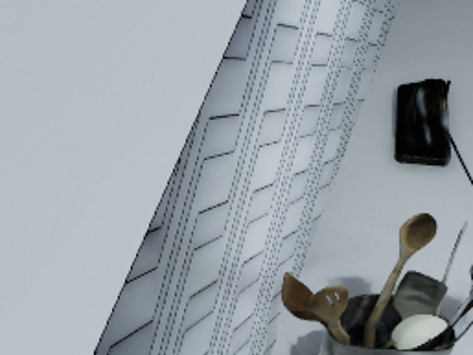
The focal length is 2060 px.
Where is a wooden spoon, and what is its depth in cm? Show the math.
Pixel: (426, 234)
Edge pixels: (364, 327), (428, 213)
Size in the image = sqrt((428 - 364)^2 + (327 - 213)^2) = 131 px
True size ≈ 21.8 cm
Distance from the camera = focal length * true size / size in the image = 2060 * 21.8 / 131 = 342.8 cm
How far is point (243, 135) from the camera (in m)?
2.326
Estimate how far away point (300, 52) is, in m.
2.637
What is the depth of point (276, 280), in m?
3.205
